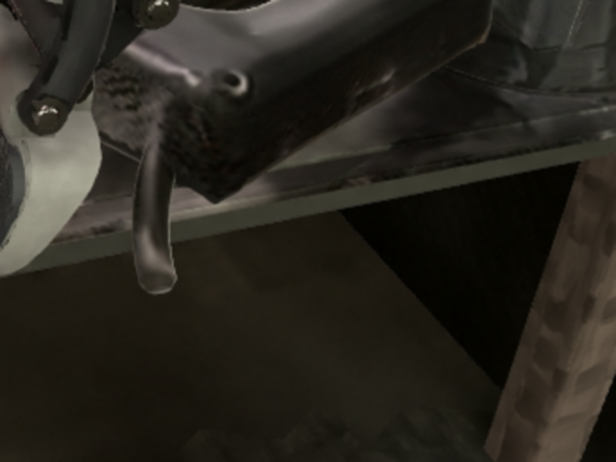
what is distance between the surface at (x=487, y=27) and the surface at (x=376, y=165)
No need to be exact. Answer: Roughly 5 centimetres in a straight line.
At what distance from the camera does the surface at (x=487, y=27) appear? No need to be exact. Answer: I'd say 37 centimetres.
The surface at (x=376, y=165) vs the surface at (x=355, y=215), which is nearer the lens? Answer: The surface at (x=376, y=165) is nearer.
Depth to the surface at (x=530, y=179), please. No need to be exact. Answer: Maybe 83 centimetres.
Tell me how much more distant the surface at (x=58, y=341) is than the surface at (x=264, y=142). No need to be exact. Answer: Around 48 centimetres deeper.
